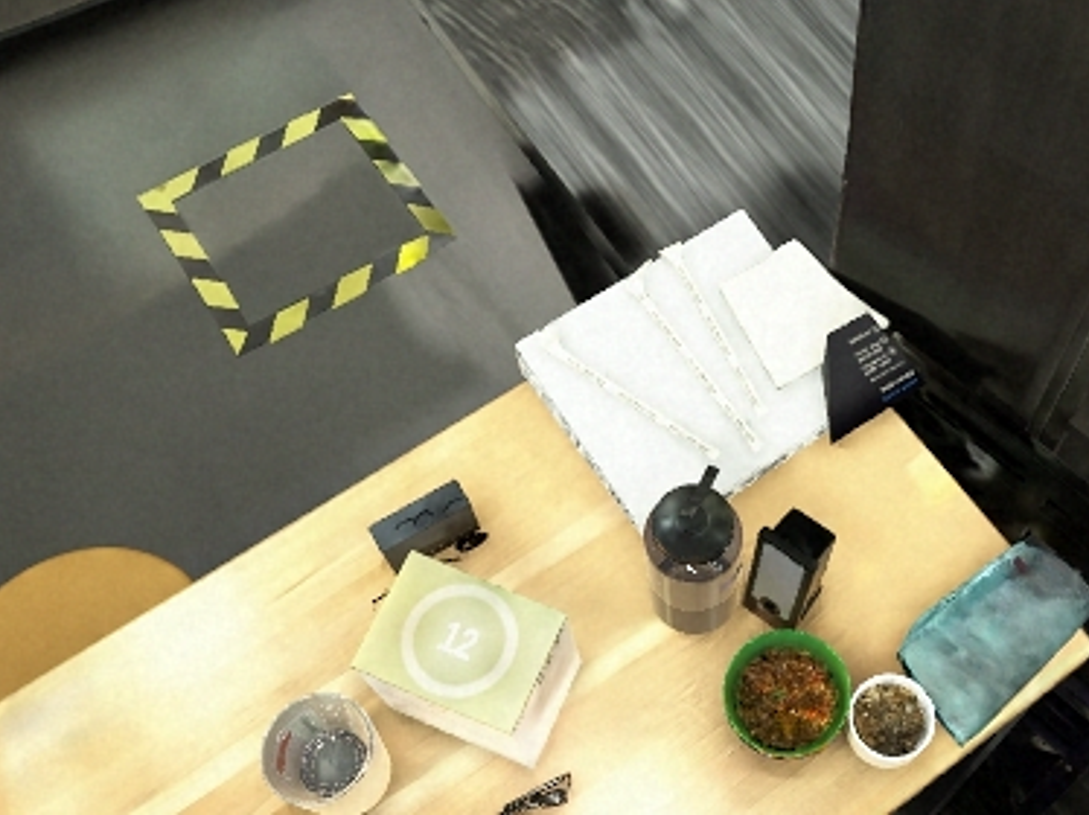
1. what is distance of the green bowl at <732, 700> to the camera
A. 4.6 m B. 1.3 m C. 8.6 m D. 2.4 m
B.
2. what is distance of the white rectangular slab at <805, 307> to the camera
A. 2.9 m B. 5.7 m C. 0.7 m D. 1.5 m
D.
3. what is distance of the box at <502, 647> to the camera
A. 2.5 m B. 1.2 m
B.
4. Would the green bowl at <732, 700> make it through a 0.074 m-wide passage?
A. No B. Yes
A.
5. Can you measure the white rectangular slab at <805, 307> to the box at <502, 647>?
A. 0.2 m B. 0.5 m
B.
